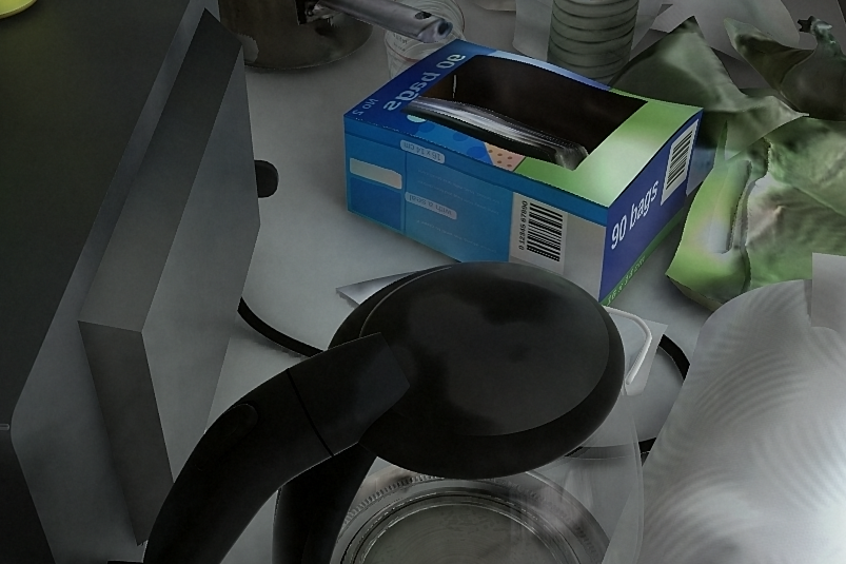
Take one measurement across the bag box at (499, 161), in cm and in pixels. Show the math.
Physical size ≈ 23.4 cm
Edge pixels: (343, 116), (682, 215)
Apparent size = sqrt((682 - 343)^2 + (215 - 116)^2) = 353 px
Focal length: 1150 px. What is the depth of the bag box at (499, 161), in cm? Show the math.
Distance = focal length * physical size / apparent size = 1150 * 23.4 / 353 = 76.2 cm
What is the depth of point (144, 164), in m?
0.53
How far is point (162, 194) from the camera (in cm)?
52.8
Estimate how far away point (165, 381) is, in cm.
51.7
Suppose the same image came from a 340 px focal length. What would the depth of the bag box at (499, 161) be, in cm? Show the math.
Distance = focal length * physical size / apparent size = 340 * 23.4 / 353 = 22.5 cm
